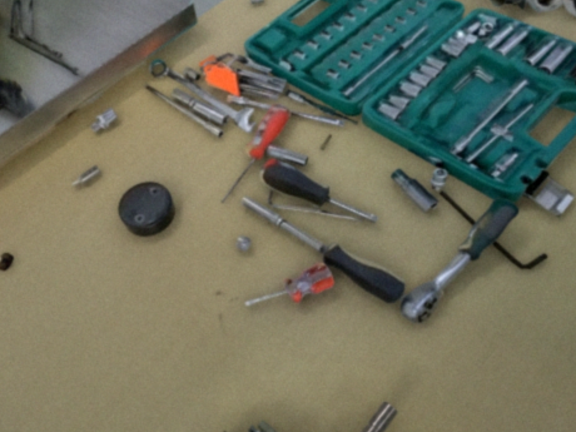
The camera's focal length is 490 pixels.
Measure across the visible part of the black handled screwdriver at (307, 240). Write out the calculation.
True span ≈ 18.8 cm
Endpoints: (240, 202), (401, 294)
Apparent span = √((401 − 240)² + (294 − 202)²) = 185 px
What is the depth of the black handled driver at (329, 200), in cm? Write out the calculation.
True span ≈ 13.0 cm
Endpoints: (261, 167), (373, 222)
Apparent span = √((373 − 261)² + (222 − 167)²) = 125 px
Distance from the camera = focal length × true span / apparent span = 490 × 13.0 / 125 = 51.0 cm
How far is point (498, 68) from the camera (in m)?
0.573
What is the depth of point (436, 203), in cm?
49.8
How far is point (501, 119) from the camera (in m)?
0.539
